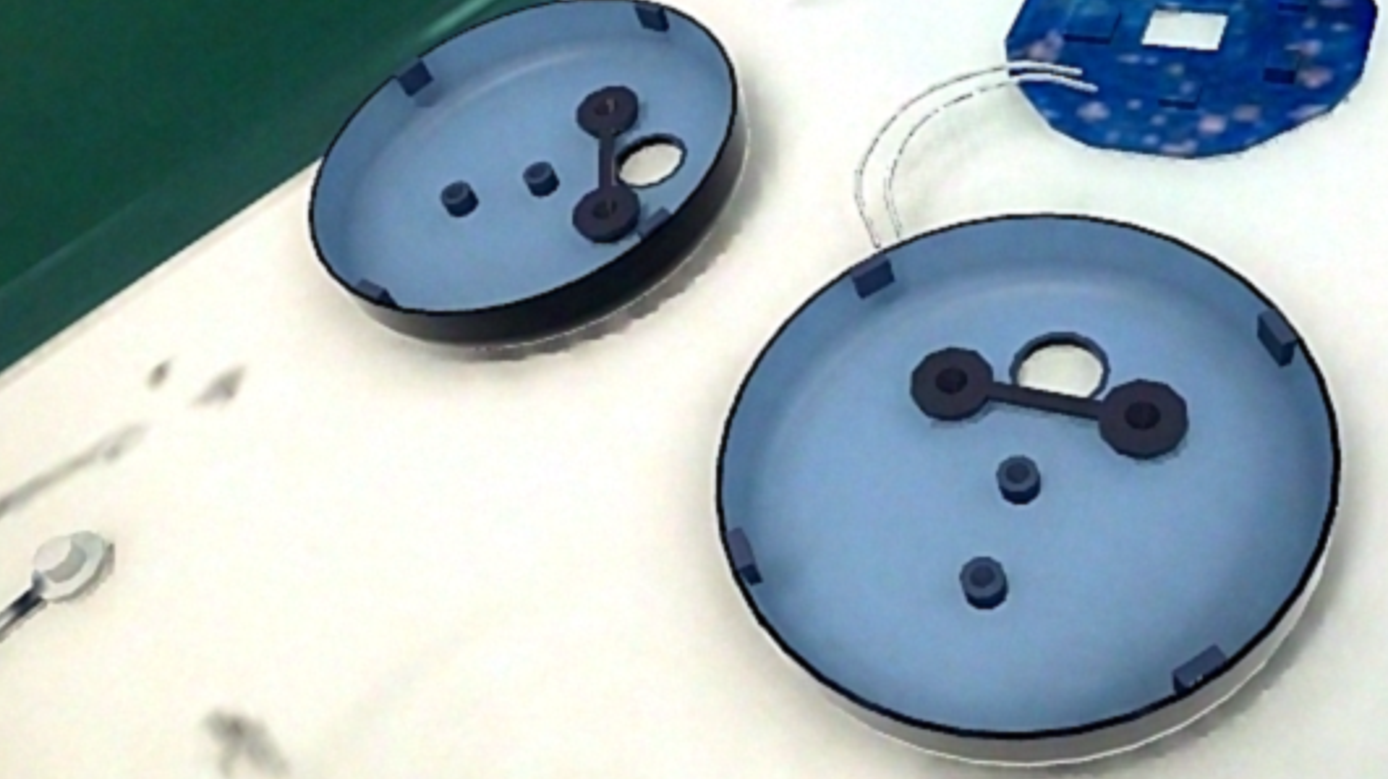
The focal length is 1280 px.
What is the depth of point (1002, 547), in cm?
13.9
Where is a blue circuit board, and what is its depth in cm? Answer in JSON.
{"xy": [1062, 69], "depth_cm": 18.2}
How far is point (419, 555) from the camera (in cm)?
15.9
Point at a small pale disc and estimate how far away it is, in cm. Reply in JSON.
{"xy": [82, 558], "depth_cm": 16.7}
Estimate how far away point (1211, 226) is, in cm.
16.4
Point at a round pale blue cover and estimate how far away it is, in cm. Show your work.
Pixel: (874, 555)
Edge pixels: (716, 488), (1337, 488)
Apparent size = 1337 - 716 = 621 px
Physical size: about 6.6 cm
Distance from the camera = focal length * physical size / apparent size = 1280 * 6.6 / 621 = 13.6 cm
